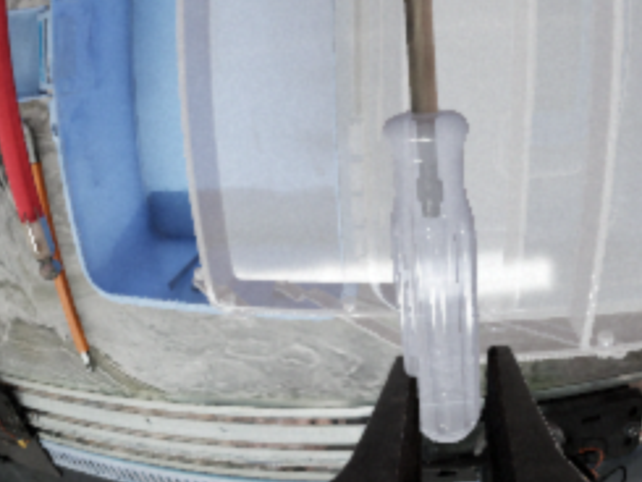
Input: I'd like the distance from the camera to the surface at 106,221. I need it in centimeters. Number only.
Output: 25.6
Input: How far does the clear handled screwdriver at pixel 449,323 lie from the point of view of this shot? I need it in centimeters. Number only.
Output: 8.0
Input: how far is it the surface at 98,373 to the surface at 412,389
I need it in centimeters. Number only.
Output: 38.2
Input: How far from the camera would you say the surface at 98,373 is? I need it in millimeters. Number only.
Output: 384
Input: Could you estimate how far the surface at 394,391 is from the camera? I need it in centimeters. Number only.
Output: 8.7
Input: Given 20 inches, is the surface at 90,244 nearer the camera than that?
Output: Yep
